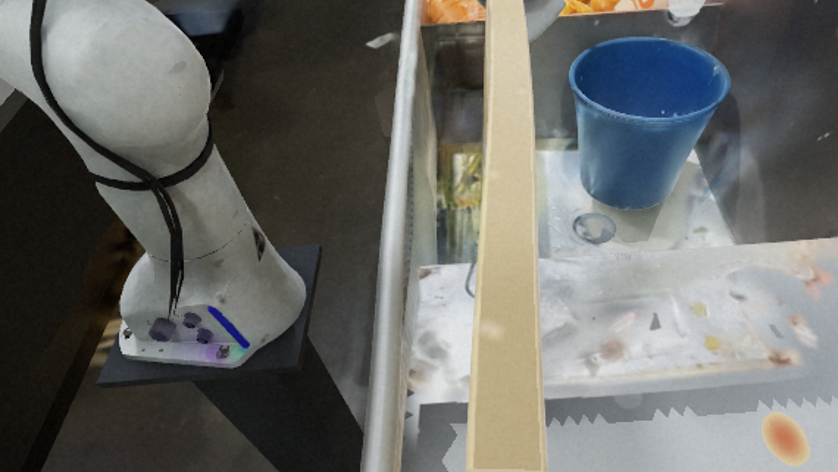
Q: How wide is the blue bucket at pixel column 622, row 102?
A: Looks like 0.27 m.
